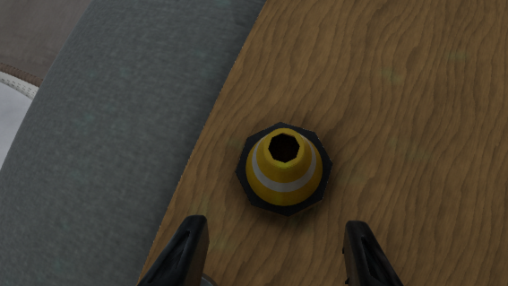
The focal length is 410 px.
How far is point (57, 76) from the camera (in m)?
0.22
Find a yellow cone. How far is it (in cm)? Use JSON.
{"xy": [275, 194], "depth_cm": 13.6}
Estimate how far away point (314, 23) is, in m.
0.17
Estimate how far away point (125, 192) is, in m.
0.18
